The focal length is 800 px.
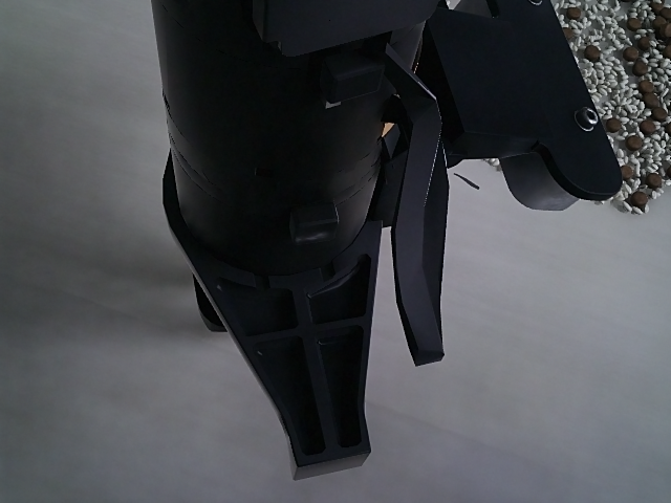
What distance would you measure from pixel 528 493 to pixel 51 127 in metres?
0.26

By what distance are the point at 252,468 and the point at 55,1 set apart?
9.87 inches

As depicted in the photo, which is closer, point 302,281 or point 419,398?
point 302,281

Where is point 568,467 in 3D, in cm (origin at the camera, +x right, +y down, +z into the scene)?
(9.3, 8.6, 31.8)

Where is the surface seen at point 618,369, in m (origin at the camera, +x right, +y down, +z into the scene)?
(0.119, 0.050, 0.337)

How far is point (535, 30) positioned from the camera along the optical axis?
230 millimetres

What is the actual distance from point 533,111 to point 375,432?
0.517ft

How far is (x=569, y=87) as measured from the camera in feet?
0.74

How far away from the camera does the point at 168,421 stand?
12.37 inches

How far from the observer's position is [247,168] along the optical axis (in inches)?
6.89

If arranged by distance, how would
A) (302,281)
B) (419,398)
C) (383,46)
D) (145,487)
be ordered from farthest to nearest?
(419,398) → (145,487) → (302,281) → (383,46)

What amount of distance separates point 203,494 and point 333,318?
117 millimetres

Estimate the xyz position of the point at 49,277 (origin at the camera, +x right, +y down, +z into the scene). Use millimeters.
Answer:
(-120, 11, 336)

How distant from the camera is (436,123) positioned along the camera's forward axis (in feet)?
0.51

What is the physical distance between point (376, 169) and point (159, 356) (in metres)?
0.16

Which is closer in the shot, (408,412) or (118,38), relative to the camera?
(408,412)

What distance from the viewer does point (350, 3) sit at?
129mm

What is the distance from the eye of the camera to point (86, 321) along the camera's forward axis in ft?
1.08

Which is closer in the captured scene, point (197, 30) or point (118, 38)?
point (197, 30)

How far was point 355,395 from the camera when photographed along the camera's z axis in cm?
21.5

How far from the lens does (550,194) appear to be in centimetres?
22.1

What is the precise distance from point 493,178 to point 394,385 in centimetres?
11.1

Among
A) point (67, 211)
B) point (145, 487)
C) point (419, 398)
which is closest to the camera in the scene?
point (145, 487)
